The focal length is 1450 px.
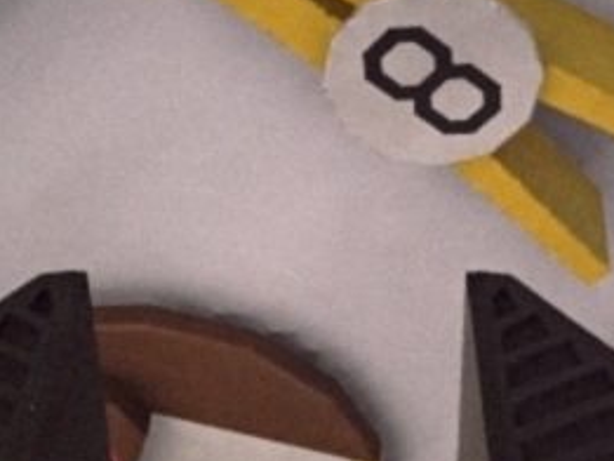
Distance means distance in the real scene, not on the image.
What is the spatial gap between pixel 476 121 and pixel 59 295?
6.6 cm

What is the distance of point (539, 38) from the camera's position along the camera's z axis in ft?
0.586

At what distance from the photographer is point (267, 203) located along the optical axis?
21.9cm

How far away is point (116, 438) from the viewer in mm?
234

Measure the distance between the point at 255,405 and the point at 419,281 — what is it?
0.035 metres

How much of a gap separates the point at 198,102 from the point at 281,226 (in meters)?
0.026

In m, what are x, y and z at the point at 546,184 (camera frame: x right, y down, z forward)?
(0.032, -0.006, 0.195)

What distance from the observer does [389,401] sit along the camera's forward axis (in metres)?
0.248

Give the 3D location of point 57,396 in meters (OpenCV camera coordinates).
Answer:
(-0.022, 0.014, 0.126)

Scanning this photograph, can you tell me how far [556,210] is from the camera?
0.635 ft

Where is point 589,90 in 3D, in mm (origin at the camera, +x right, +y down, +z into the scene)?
(35, -17, 178)

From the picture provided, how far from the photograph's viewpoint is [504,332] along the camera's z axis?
12.9 cm

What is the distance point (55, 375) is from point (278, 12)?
64 millimetres

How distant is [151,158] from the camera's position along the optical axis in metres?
0.215

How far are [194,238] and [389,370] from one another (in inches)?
1.66

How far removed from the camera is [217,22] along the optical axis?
19.8 cm

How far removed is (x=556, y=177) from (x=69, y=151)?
0.071m

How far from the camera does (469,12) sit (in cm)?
16.9
